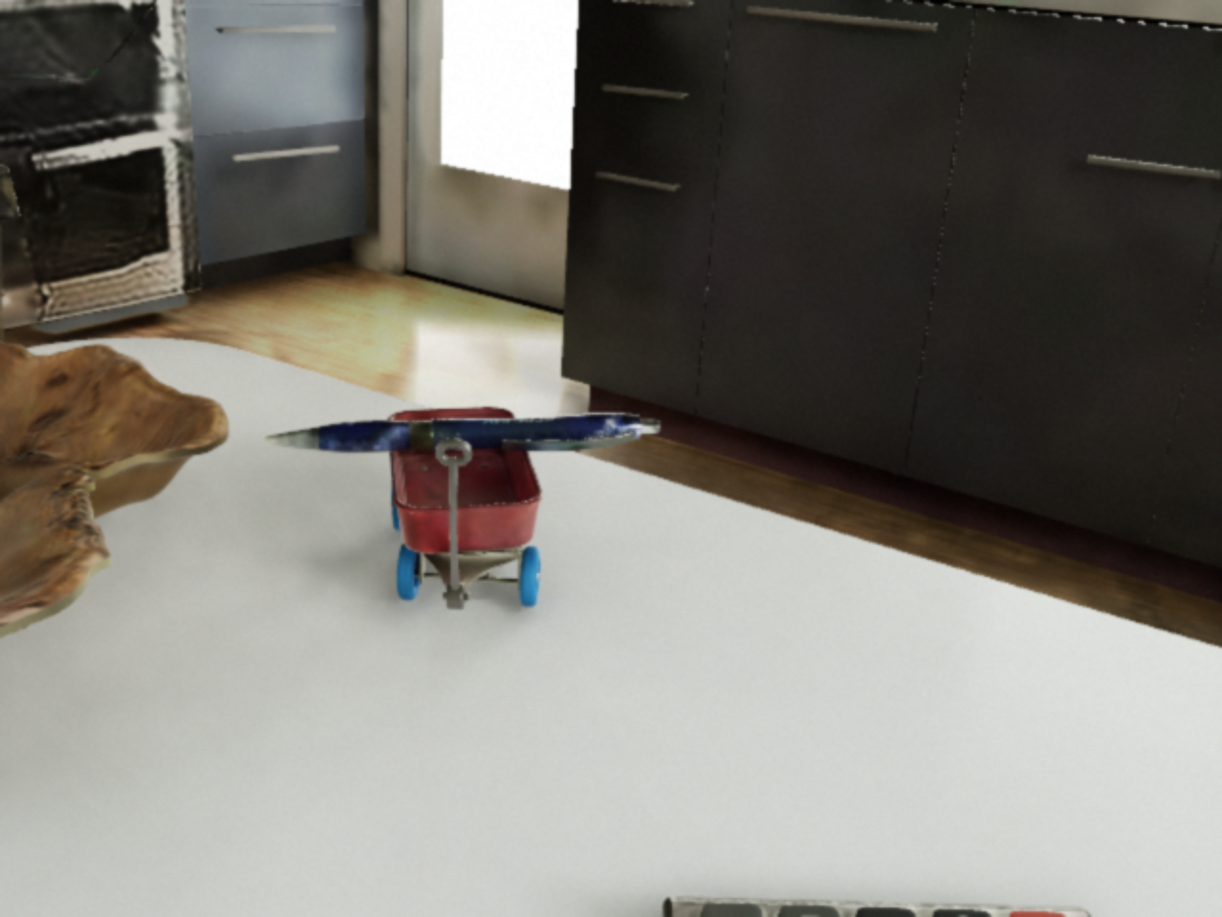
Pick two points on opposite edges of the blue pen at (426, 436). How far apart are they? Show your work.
Real size ≈ 14.3 cm
Endpoints: (263, 442), (660, 429)
Size in the image = √((660 − 263)² + (442 − 429)²) = 397 px
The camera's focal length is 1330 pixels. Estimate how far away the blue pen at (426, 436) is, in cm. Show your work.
Depth = focal length × real size / size in the image = 1330 × 14.3 / 397 = 47.9 cm
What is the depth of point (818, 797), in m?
0.371
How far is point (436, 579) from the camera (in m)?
0.482
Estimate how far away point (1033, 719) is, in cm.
41.3
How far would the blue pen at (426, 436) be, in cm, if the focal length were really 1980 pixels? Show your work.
Depth = focal length × real size / size in the image = 1980 × 14.3 / 397 = 71.3 cm
